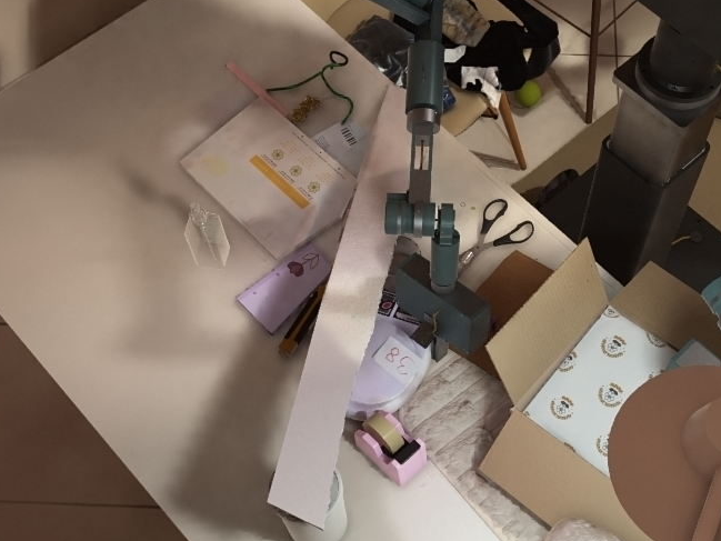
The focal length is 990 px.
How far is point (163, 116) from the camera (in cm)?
178.9
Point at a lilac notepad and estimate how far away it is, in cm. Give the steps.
Pixel: (300, 284)
Edge pixels: (254, 317), (319, 252)
Apparent size = sqrt((319 - 254)^2 + (317 - 252)^2) = 92 px
Actual size: about 15.9 cm
Depth = focal length * actual size / apparent size = 990 * 15.9 / 92 = 171.1 cm
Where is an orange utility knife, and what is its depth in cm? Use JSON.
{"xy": [313, 308], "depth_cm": 161.8}
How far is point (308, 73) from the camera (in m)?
1.826
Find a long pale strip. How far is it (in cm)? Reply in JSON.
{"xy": [290, 493], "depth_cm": 131.3}
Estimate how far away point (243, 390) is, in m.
1.579
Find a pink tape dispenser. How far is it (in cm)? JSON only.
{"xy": [401, 466], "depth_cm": 144.9}
